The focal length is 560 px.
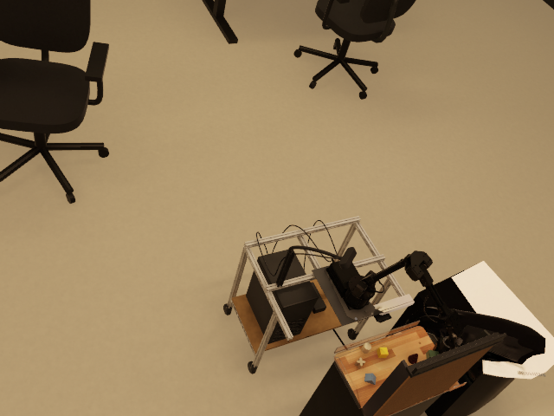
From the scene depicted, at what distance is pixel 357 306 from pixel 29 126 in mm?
1619

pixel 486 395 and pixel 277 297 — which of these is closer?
pixel 277 297

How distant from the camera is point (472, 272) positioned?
7.948 ft

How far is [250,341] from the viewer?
2342 millimetres

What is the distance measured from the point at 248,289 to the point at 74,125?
1092mm

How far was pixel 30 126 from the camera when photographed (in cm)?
246.9

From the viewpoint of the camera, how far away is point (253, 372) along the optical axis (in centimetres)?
239.5

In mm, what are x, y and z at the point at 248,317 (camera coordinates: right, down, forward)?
(-121, 472, 2408)

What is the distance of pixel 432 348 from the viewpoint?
2.067m

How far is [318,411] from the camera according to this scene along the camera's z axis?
7.112ft

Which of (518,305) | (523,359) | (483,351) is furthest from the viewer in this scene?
(518,305)

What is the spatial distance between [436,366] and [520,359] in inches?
30.04

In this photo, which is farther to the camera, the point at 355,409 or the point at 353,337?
the point at 353,337

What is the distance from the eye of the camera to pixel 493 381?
2.237 meters

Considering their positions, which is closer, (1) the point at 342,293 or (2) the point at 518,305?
(1) the point at 342,293

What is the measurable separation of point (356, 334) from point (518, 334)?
0.700m

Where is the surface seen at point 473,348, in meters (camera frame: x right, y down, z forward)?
(0.571, 0.410, 1.626)

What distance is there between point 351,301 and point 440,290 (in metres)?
0.488

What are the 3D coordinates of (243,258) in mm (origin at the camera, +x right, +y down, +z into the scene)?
(-134, 204, 2243)

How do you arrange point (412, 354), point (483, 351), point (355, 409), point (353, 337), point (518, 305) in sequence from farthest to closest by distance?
point (353, 337)
point (518, 305)
point (412, 354)
point (355, 409)
point (483, 351)

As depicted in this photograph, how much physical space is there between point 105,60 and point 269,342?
4.732 ft

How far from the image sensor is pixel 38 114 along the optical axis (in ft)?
8.190

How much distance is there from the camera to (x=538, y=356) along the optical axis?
2.207 metres
